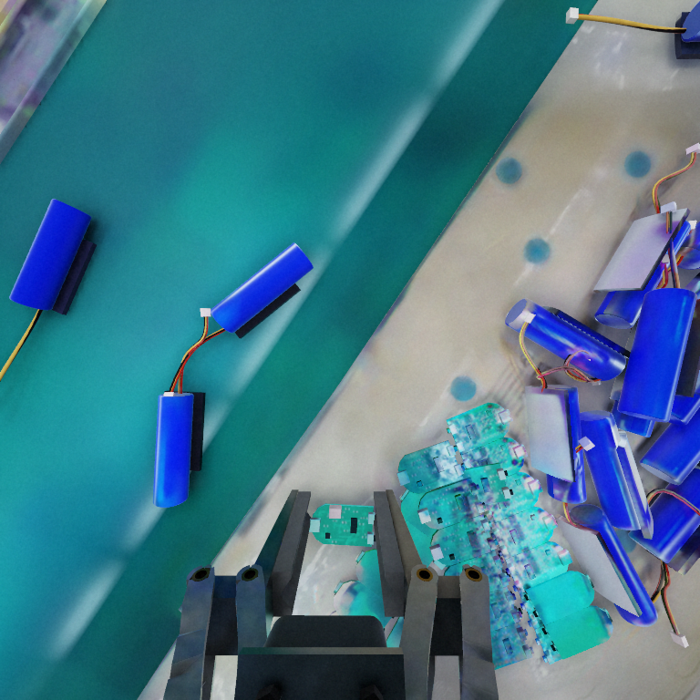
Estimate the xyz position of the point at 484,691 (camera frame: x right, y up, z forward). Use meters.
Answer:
(0.034, -0.086, 0.075)

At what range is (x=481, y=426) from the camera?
192 mm

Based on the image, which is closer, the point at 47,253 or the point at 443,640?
the point at 443,640

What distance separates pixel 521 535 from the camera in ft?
0.628

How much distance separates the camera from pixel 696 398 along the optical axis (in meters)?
0.173

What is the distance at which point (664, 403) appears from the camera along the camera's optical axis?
0.145 metres

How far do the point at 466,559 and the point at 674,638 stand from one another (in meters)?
0.126

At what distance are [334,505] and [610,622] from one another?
0.186m

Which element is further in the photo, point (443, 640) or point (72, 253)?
point (72, 253)

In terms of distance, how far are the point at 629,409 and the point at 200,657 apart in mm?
204

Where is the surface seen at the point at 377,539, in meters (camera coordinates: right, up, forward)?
(0.015, -0.102, 0.161)

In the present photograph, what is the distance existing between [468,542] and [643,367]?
13.9 cm

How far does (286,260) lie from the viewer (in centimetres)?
18.0

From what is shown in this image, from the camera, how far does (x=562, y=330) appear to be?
0.173 metres

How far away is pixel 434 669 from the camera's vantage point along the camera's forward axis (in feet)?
0.341

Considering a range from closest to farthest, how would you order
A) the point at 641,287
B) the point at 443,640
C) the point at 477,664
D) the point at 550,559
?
the point at 477,664
the point at 443,640
the point at 641,287
the point at 550,559

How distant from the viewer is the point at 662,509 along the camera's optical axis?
18.1 cm
